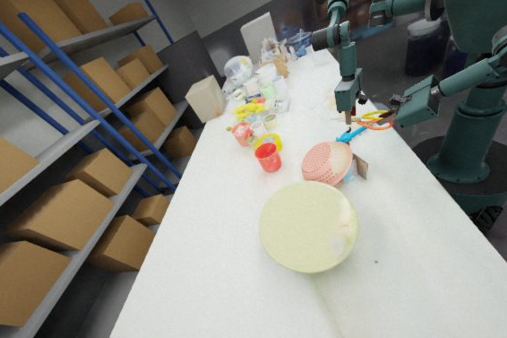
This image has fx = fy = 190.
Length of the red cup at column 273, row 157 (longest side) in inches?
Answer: 5.9 in.
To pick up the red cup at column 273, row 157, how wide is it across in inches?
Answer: 4.1 in.
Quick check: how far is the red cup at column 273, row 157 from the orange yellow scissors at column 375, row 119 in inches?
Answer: 16.5 in.
